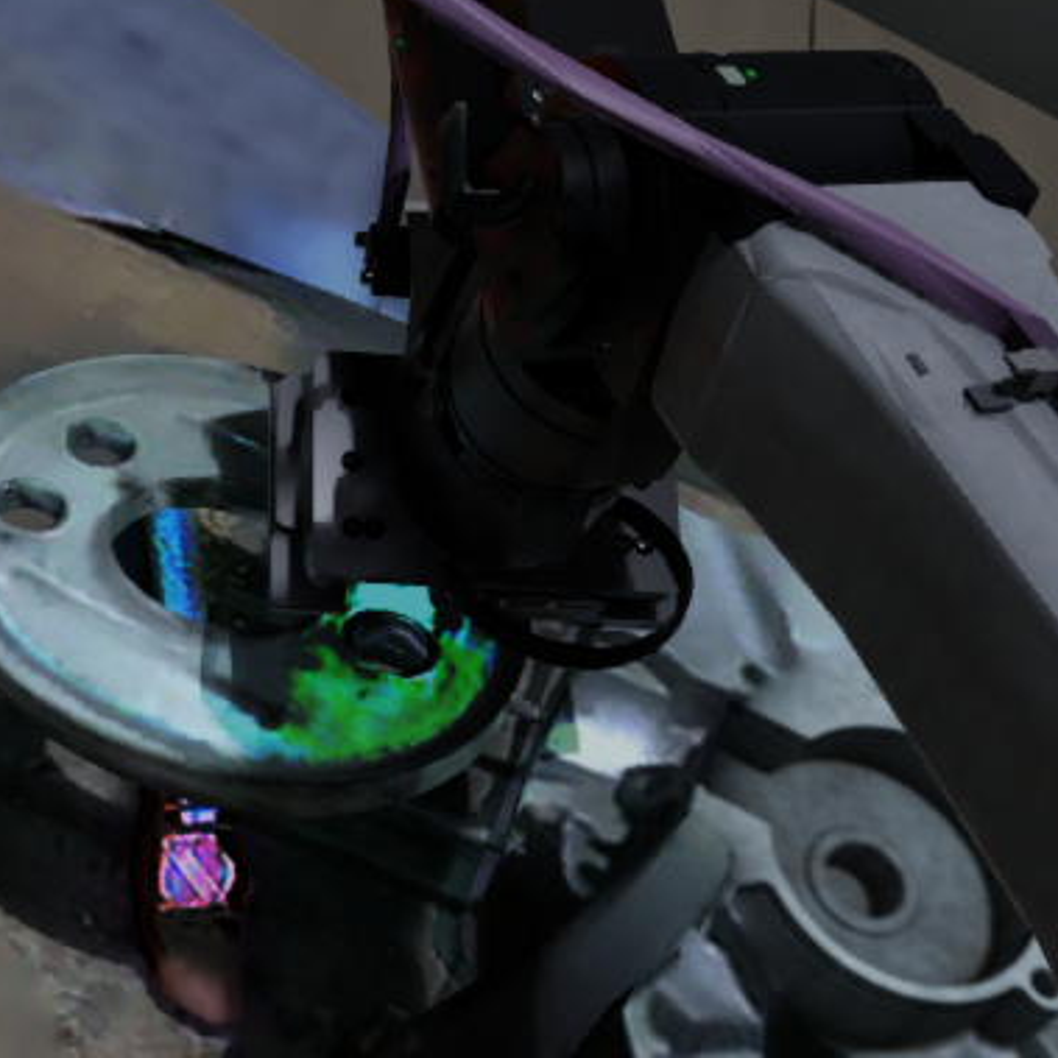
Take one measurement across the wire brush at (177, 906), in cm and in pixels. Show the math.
Actual size ~ 3.8 cm
Edges: (131, 903), (245, 912)
Apparent size = sqrt((245 - 131)**2 + (912 - 903)**2) = 114 px
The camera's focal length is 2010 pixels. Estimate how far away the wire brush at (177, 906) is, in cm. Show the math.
Depth = focal length * actual size / apparent size = 2010 * 3.8 / 114 = 67.0 cm
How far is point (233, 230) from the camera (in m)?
1.127
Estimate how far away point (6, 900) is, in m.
0.678
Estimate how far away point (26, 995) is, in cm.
65.9
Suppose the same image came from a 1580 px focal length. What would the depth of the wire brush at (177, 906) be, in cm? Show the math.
Depth = focal length * actual size / apparent size = 1580 * 3.8 / 114 = 52.7 cm
